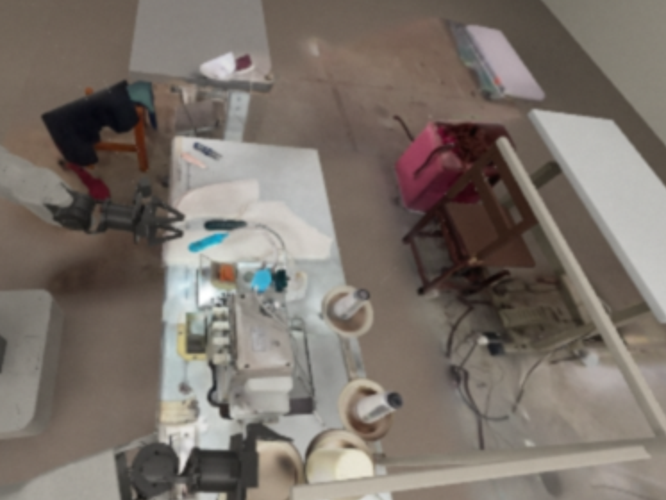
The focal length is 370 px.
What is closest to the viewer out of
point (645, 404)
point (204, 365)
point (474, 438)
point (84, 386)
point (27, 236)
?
point (645, 404)

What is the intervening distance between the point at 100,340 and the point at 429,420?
154.9 centimetres

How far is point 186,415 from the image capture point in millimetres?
811

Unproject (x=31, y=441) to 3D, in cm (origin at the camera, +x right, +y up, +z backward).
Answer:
(-113.3, -71.6, -120.0)

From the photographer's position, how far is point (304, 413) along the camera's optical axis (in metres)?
0.94

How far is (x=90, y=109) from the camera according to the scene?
161.9 cm

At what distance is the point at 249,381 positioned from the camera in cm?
74.9

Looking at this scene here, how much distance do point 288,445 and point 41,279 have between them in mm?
1497

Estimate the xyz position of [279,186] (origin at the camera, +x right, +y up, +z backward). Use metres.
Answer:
(-0.204, 0.220, -1.264)

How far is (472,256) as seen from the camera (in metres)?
1.86

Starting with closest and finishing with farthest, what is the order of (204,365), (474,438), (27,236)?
1. (204,365)
2. (27,236)
3. (474,438)

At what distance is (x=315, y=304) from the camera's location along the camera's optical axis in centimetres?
108.6

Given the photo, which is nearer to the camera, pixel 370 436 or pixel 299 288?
pixel 370 436

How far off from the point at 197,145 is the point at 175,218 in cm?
58.5

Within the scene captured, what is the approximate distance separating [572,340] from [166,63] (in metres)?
2.30

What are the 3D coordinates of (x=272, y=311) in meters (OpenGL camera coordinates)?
(-0.143, -0.131, -0.789)

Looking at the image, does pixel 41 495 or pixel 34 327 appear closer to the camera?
pixel 41 495

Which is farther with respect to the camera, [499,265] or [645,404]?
[499,265]

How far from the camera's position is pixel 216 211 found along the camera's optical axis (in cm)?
111.0

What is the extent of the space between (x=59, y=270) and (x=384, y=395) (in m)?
1.59

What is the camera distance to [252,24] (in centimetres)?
169.4

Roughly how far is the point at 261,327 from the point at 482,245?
150.6 cm

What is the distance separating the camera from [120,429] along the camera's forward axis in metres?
1.34
